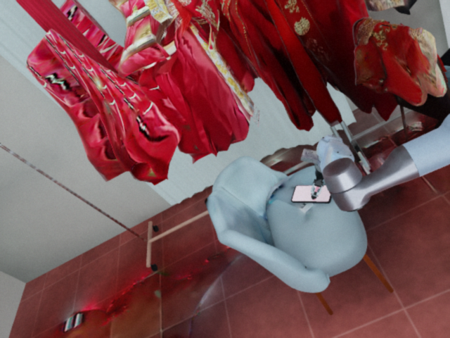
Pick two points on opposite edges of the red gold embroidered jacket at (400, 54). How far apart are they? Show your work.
Real span ≈ 24.9 cm
Edges: (392, 93), (406, 26)
Apparent span = √((406 − 392)² + (93 − 26)²) = 68 px
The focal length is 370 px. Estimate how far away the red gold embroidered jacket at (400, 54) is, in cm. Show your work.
Distance = focal length × real span / apparent span = 370 × 24.9 / 68 = 135.5 cm
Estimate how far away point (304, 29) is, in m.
1.501
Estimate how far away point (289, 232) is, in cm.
153.5
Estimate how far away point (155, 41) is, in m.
1.260
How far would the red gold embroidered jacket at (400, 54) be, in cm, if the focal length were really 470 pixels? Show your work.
Distance = focal length × real span / apparent span = 470 × 24.9 / 68 = 172.1 cm
